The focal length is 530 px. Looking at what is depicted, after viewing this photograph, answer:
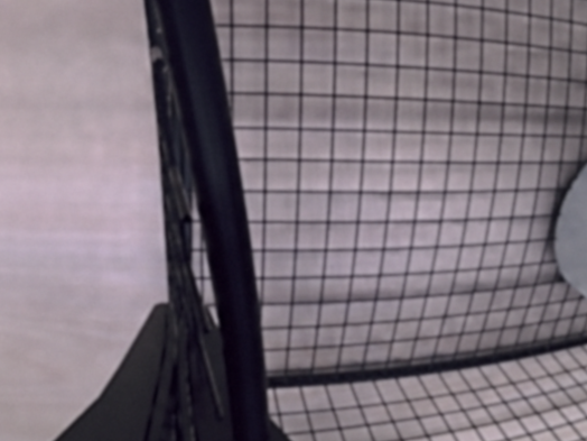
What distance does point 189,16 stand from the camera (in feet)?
0.118

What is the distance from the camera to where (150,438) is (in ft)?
0.180

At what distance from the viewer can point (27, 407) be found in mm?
237

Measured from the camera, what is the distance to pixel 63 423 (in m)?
0.244

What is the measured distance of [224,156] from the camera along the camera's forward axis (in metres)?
0.042

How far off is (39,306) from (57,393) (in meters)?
0.053

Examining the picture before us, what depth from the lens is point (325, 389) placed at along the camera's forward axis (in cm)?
26.3

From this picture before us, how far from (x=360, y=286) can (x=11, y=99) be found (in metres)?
0.172

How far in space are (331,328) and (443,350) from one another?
0.068m

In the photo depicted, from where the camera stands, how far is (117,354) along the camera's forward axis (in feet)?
0.763

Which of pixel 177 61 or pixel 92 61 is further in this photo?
pixel 92 61

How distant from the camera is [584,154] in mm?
241

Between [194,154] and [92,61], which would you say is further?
[92,61]

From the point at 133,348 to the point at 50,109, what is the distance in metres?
0.143

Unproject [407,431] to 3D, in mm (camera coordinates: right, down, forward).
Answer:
(69, 123, 289)

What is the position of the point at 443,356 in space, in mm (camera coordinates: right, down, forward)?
(77, 69, 257)
